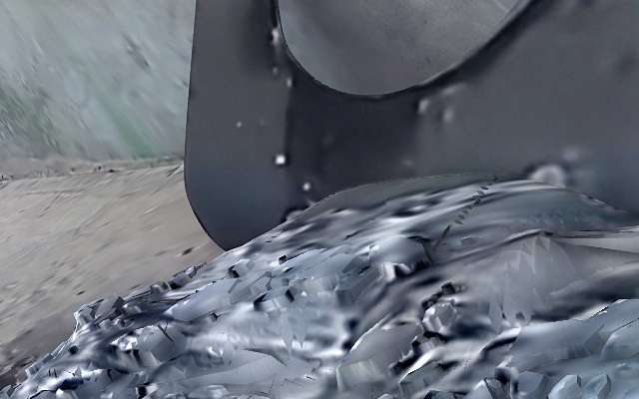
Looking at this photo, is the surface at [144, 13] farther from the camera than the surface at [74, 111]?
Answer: no
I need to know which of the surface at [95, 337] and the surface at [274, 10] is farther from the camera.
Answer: the surface at [274, 10]
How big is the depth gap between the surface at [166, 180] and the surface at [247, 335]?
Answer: 365mm
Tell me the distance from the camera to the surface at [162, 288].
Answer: 419mm
